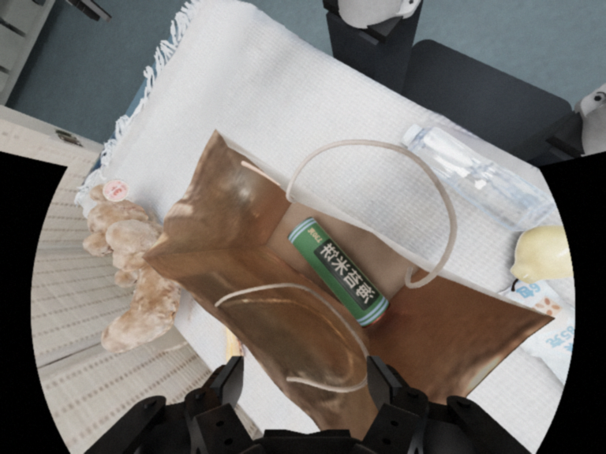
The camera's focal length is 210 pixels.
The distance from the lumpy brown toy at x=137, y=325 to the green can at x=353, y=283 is 0.387 metres.
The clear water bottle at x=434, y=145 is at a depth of 0.344 metres.
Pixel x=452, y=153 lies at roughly 0.336 metres from the camera.
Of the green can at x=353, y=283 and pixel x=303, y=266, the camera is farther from pixel x=303, y=266.
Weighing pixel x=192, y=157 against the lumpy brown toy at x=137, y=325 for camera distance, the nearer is the lumpy brown toy at x=137, y=325.
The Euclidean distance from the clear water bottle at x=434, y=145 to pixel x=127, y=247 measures 0.565 metres.
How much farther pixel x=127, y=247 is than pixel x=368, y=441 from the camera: 0.333 metres.
